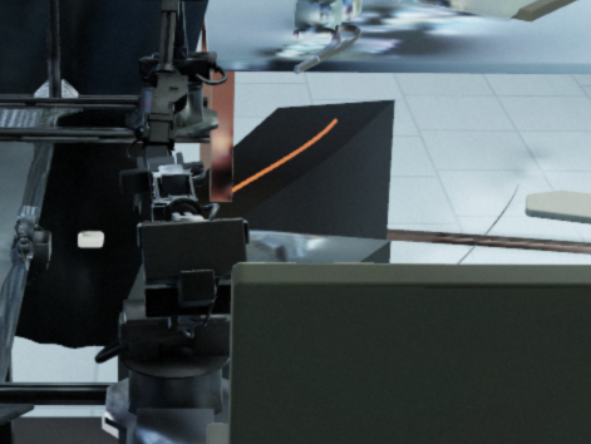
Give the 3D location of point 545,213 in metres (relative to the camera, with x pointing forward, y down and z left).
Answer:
(2.635, -0.014, -0.414)

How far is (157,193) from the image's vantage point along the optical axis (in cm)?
173.4

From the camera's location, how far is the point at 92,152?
2.81 metres

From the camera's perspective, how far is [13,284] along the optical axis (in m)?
2.07

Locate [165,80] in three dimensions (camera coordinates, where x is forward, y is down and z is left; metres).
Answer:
(2.255, -0.203, 0.188)

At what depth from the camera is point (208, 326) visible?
1699 millimetres

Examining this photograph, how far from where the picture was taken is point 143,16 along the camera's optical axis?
2.77 meters

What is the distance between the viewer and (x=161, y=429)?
164.5 centimetres

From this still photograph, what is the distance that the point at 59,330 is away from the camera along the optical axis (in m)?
2.97

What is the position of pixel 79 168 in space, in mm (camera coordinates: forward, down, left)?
(2829, -96, 390)

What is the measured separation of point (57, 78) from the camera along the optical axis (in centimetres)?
270.0

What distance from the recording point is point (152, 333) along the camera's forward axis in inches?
66.68
